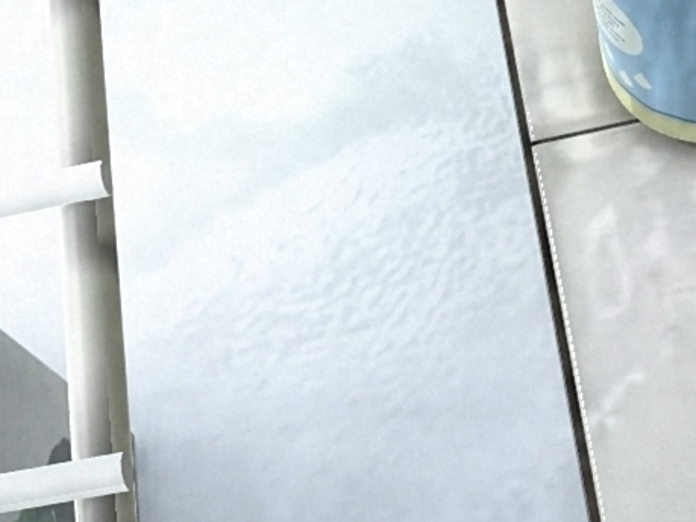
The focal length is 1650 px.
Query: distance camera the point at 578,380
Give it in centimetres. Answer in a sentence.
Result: That's 46.6 cm.
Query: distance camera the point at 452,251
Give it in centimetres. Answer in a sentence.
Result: That's 48.5 cm.
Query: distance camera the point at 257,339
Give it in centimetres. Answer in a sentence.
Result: That's 48.9 cm.
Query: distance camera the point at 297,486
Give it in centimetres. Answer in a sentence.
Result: That's 47.1 cm.
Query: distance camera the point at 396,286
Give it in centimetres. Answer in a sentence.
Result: That's 48.5 cm.
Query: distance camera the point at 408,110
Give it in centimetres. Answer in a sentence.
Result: That's 50.3 cm.
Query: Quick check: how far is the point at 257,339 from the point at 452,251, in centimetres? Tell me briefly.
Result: About 6.3 cm.
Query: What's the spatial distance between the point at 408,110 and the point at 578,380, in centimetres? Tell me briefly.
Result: Close to 9.9 cm.
